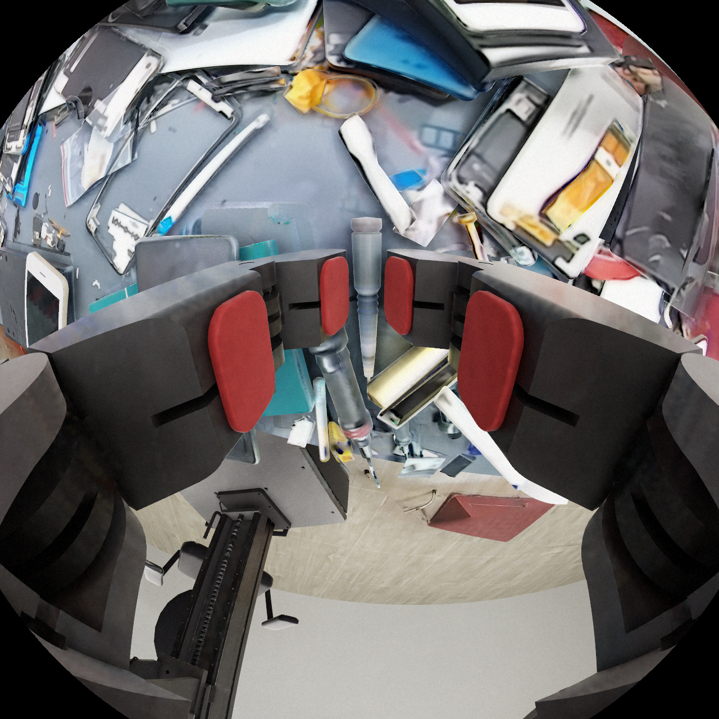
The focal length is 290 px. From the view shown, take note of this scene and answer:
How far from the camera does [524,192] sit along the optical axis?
12.3cm

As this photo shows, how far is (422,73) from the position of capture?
9.4 centimetres

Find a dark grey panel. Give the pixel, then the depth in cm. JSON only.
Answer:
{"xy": [653, 213], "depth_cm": 10.4}

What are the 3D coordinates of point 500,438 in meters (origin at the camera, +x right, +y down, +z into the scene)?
(0.035, 0.020, 0.066)

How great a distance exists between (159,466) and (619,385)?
95 mm

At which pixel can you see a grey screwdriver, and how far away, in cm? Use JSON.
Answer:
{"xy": [371, 260], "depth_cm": 14.6}

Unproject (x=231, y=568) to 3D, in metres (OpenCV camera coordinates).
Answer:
(-0.327, 0.531, 0.567)

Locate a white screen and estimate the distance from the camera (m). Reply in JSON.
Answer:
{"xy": [555, 191], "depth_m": 0.120}

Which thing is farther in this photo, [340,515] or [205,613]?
[340,515]

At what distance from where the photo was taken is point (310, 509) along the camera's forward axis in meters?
0.754

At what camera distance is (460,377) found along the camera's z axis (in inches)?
3.36

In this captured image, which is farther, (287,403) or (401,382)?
(287,403)

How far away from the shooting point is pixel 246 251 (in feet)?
0.466

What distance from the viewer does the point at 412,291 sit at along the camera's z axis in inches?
4.65

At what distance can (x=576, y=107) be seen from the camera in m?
0.092

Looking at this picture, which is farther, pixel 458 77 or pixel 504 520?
pixel 504 520

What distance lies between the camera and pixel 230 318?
6.0 cm

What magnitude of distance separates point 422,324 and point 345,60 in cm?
15.1

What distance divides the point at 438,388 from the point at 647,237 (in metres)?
0.178

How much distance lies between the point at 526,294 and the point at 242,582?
0.758 meters
